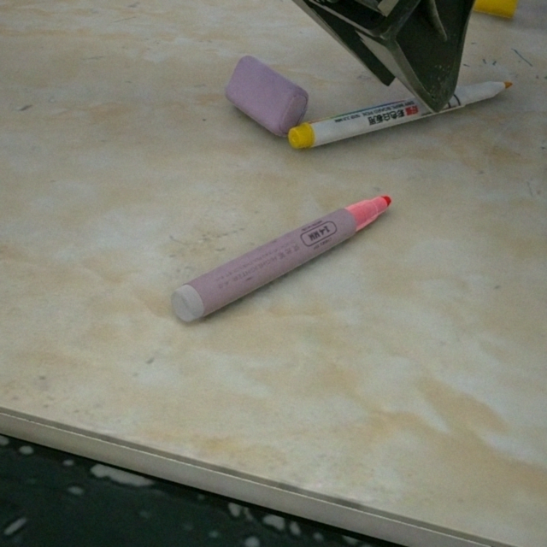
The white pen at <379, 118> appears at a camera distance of 36.6 cm.
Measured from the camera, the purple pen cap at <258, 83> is 36.1 cm away.
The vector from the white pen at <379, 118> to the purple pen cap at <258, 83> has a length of 5.6 cm.
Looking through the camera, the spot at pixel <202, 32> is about 45.5 cm away.
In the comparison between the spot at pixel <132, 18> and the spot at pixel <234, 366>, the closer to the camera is the spot at pixel <234, 366>.
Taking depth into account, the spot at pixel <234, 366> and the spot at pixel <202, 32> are 26.8 cm apart.
